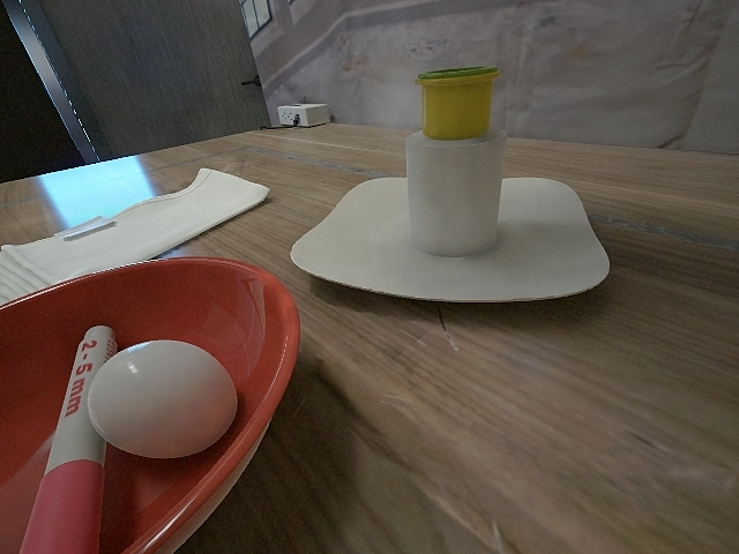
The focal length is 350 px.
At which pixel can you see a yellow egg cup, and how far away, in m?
(457, 111), 0.218 m

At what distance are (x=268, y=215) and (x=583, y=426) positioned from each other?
34.1cm

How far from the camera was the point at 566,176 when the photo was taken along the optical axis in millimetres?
404

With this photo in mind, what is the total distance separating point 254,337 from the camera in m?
0.173

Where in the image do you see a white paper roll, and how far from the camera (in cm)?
(468, 219), 24.5 cm

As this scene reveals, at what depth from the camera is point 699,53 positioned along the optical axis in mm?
395

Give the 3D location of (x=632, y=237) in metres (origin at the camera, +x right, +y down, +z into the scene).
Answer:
(0.204, -0.031, 0.271)

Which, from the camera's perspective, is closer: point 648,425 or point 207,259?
point 648,425

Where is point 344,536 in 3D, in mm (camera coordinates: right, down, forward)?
(-8, 88, 119)

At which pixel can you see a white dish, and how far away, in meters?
(366, 236), 0.305 meters

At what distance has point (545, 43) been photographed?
1.619ft

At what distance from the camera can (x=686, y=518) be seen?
0.114 metres

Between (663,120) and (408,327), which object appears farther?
(663,120)

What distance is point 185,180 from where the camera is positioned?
0.553m

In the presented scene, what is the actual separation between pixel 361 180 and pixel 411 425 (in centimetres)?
36.8

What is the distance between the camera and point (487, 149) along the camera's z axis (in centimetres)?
22.3

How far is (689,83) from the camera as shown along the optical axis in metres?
0.413

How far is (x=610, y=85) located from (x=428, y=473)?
55.5 centimetres

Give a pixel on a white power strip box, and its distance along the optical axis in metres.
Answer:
(301, 114), 0.881 metres

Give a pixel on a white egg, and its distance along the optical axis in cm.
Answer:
(148, 401), 12.1 cm

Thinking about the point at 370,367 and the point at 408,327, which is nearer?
the point at 370,367

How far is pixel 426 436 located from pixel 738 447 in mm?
116
